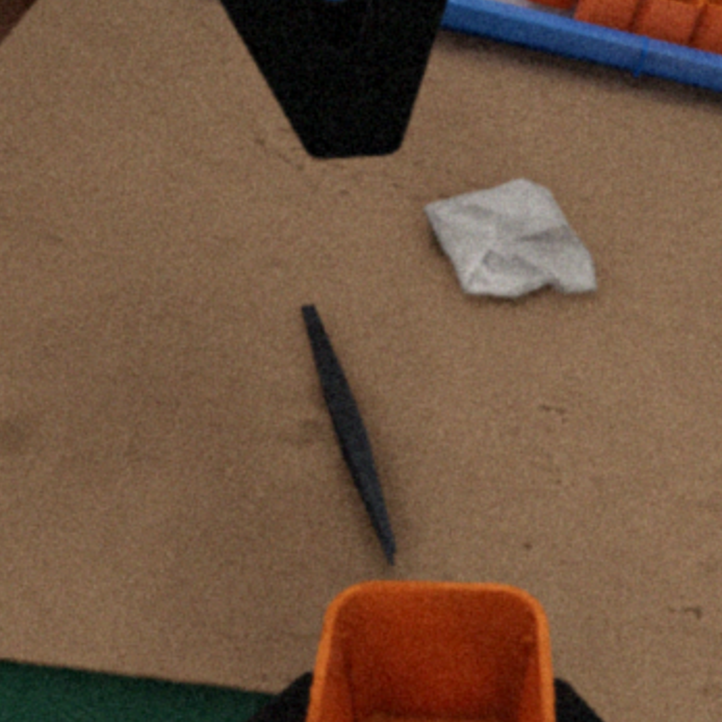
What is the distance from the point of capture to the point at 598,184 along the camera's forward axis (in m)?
0.387

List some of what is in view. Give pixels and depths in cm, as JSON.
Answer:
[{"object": "blue tray", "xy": [469, 11], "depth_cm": 44.4}, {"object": "orange open-top container", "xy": [485, 668], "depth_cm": 11.6}]

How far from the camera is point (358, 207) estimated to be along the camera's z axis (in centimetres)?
35.9

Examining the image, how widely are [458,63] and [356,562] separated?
1.001 feet

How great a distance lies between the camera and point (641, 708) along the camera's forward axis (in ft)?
0.695

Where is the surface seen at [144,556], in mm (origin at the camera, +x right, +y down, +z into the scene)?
(-65, 62, 241)

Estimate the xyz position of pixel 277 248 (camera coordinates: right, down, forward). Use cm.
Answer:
(-3.1, -4.2, 33.7)

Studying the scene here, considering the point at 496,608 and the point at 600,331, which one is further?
the point at 600,331

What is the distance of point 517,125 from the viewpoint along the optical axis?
412 mm

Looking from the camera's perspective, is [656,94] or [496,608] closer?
[496,608]

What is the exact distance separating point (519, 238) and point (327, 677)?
0.266 m

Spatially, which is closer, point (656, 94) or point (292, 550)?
point (292, 550)

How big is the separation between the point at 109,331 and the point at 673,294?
0.234 m

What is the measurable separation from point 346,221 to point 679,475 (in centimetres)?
17.8

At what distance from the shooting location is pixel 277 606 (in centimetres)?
23.1

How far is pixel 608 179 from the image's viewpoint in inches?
15.35

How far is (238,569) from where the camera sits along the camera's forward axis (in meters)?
0.239

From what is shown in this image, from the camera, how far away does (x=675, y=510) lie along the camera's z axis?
261 mm
